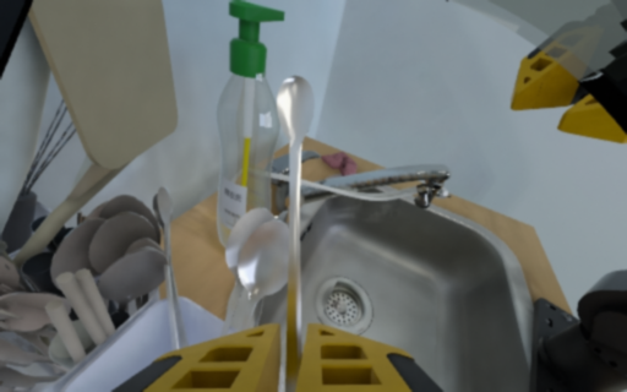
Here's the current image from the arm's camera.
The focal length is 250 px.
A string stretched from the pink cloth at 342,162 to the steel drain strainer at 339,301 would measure thirty centimetres.
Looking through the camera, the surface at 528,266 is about forty-five centimetres away.
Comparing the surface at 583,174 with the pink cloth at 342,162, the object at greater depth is the surface at 583,174.
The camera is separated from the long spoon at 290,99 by nine centimetres.
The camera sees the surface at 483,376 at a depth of thirty-seven centimetres.
